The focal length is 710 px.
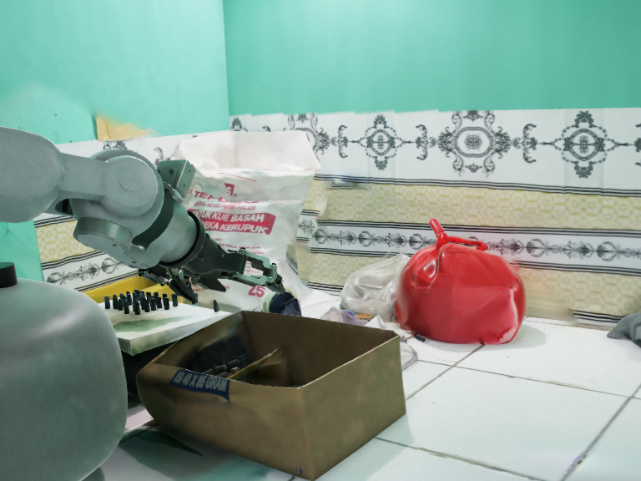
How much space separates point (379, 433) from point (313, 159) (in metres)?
0.895

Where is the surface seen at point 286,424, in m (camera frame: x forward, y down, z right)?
(0.956, 0.249, -0.046)

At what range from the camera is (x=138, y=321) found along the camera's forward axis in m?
1.349

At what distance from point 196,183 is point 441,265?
687 millimetres

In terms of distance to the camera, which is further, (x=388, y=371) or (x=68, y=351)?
(x=388, y=371)

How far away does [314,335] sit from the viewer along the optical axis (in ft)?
4.057

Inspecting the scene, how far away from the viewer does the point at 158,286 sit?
170.3cm

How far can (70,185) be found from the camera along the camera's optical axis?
679mm

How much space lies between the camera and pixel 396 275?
1.721 metres

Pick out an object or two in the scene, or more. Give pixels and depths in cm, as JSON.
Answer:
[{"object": "brown cardboard box", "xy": [348, 356], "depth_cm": 119.6}, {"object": "red plastic bag", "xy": [463, 306], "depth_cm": 142.0}]

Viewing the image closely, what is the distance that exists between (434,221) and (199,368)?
24.88 inches

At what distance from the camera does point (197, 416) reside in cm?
104.3

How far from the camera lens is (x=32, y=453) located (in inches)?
32.06

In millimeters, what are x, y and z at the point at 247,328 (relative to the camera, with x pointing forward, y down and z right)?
(1344, 167, -139)

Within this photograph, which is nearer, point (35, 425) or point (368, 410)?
point (35, 425)

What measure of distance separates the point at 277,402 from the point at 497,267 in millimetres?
652

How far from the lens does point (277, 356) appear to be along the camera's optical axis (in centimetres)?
130.3

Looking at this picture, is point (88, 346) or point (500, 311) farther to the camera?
point (500, 311)
